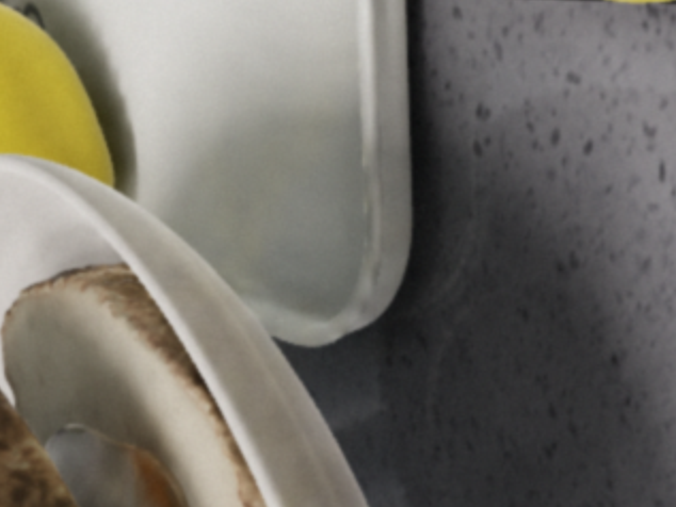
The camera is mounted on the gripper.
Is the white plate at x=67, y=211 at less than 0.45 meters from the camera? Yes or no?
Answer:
Yes
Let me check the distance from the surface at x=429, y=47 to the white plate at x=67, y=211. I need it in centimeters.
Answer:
7.4 centimeters
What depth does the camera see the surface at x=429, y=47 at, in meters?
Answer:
0.201 meters
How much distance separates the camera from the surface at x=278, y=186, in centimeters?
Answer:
24.4 centimeters
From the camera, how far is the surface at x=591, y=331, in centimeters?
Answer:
17.9 centimeters
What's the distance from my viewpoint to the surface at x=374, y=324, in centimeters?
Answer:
23.1 centimeters
